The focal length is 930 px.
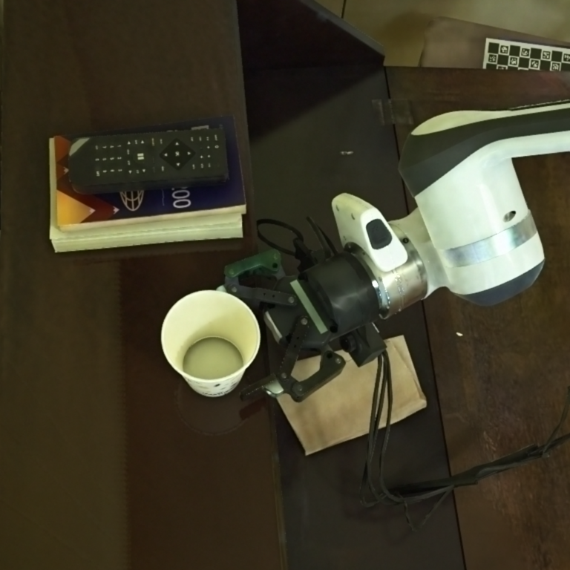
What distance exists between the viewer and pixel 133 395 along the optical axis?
0.933m

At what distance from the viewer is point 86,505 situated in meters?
0.892

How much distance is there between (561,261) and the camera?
132.8 centimetres

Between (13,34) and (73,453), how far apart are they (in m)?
0.499

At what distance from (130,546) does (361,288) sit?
1.085ft

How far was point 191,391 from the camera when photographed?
938 millimetres

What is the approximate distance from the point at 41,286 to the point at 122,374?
5.11 inches

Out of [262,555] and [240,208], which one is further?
[240,208]

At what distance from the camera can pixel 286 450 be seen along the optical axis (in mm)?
1178

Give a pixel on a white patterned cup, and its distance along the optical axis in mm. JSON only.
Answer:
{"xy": [216, 329], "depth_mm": 934}

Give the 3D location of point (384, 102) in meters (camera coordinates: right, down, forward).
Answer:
(0.146, -0.269, 1.374)

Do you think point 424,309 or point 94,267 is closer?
point 94,267

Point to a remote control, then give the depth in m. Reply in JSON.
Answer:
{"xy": [168, 152], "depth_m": 0.945}

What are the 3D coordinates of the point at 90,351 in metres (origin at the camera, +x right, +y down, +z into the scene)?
(-0.197, 0.068, 0.948)

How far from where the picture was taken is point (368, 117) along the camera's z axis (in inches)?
53.67

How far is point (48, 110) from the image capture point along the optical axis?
1048 millimetres

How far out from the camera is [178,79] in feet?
3.516

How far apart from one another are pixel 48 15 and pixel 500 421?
2.485ft

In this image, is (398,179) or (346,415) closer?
(346,415)
